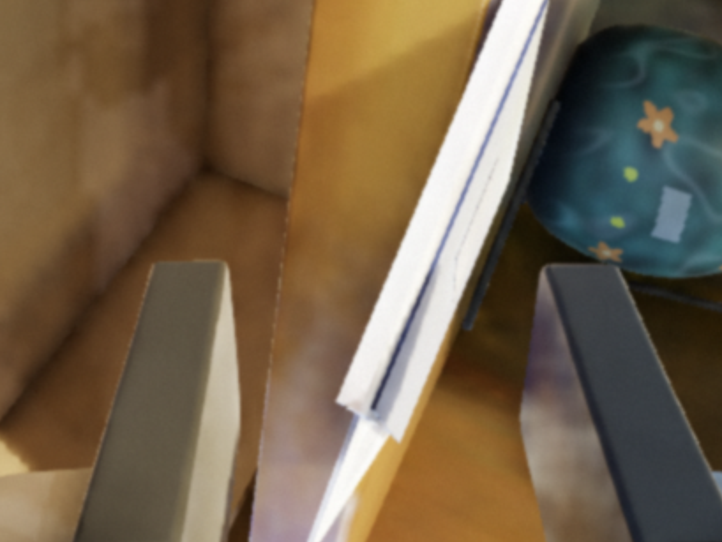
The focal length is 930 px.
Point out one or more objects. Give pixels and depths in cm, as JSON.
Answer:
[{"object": "cord", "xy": [638, 286], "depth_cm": 40.1}, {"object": "booklet", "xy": [442, 239], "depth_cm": 10.1}]

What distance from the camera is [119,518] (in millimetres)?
60

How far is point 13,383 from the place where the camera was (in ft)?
1.027

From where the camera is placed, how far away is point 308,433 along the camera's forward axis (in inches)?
6.38

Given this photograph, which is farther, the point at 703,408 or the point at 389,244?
the point at 703,408

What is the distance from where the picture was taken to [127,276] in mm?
363

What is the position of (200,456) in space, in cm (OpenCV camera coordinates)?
(-1.2, 1.4, 6.9)

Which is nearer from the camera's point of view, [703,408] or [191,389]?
[191,389]

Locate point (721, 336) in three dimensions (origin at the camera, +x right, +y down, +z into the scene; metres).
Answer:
(0.155, 0.028, 0.403)

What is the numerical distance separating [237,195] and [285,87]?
0.198ft

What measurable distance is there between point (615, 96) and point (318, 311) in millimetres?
252

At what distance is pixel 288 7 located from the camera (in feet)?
1.100

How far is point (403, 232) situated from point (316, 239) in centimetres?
1.4

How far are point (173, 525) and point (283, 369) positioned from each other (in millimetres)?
92

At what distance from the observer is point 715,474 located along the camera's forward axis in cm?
7.0

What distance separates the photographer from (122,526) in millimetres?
60

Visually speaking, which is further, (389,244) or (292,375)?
(292,375)

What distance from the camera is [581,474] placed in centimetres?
7.4
